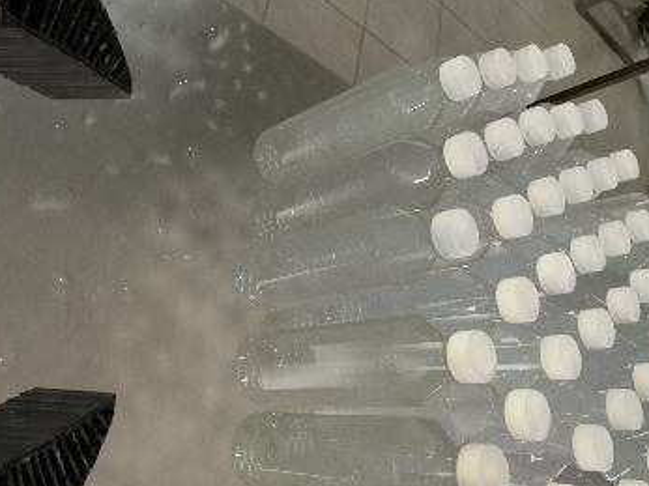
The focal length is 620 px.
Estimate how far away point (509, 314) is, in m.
0.401
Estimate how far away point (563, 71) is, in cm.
55.2
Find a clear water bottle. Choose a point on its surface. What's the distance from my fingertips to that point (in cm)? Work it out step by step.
Where the fingertips would meet: pixel (102, 240), depth: about 19.3 cm
Clear water bottle: pixel (389, 262), depth: about 39.0 cm
Ahead = object depth - fingertip depth = 39.0 - 19.3 = 19.7 cm
Right of the fingertips: about 11.7 cm
Down from the fingertips: about 3.5 cm
Straight-line distance = sqrt(ahead^2 + right^2 + down^2) = sqrt(19.7^2 + 11.7^2 + 3.5^2) = 23.2 cm
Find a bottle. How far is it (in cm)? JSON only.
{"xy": [290, 449], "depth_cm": 42.0}
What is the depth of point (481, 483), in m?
0.326
